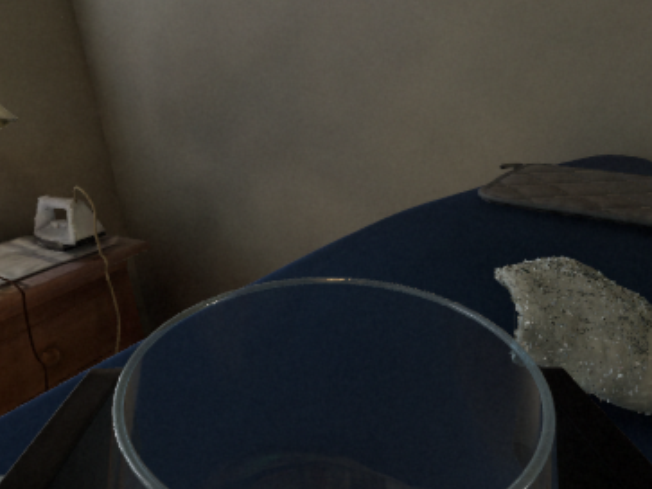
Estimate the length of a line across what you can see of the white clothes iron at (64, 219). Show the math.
True span ≈ 13.8 cm
Edge pixels: (64, 197), (64, 251)
Apparent span = 251 - 197 = 54 px
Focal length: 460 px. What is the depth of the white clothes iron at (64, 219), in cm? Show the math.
Distance from the camera = focal length × true span / apparent span = 460 × 13.8 / 54 = 117.6 cm
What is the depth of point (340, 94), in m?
0.996
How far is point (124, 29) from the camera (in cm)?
131.3
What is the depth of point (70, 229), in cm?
117.3
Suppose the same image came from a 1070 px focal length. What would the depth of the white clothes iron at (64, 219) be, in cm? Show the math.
Distance from the camera = focal length × true span / apparent span = 1070 × 13.8 / 54 = 273.4 cm
